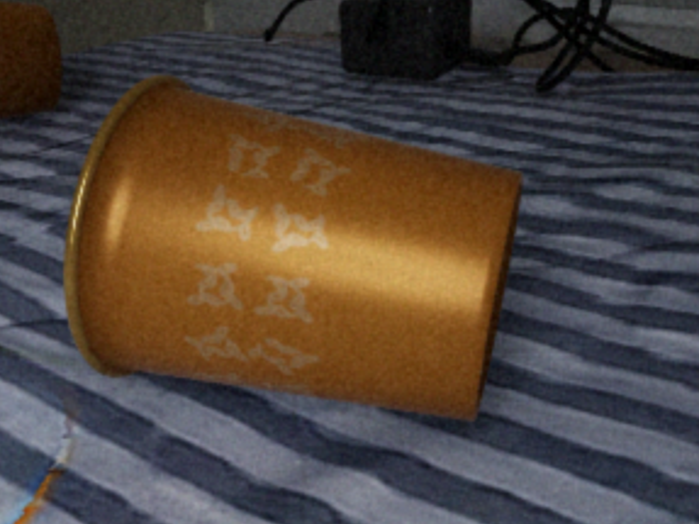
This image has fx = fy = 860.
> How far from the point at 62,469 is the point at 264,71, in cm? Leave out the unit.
34.8
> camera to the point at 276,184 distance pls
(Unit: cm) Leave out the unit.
16.5
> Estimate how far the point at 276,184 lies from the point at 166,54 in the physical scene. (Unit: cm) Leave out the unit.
41.1
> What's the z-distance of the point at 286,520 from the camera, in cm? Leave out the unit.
16.3
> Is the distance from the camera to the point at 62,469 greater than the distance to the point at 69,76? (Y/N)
N
